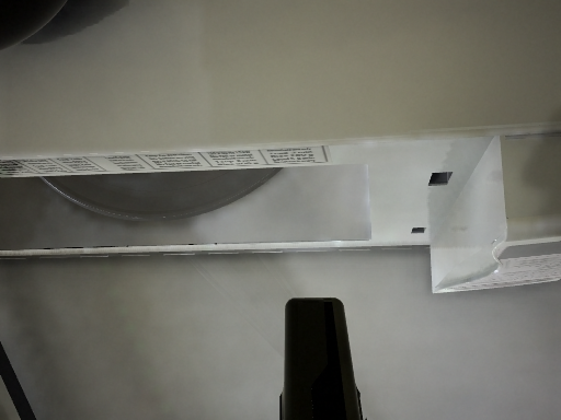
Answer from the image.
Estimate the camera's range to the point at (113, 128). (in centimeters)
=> 23.3 centimeters
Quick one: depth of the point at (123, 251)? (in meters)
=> 0.522 meters
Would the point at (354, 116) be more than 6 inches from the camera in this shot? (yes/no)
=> yes
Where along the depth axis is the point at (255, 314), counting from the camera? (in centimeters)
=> 52.1 centimeters
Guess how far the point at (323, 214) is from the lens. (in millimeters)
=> 475 millimeters
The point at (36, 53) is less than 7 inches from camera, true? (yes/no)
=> no
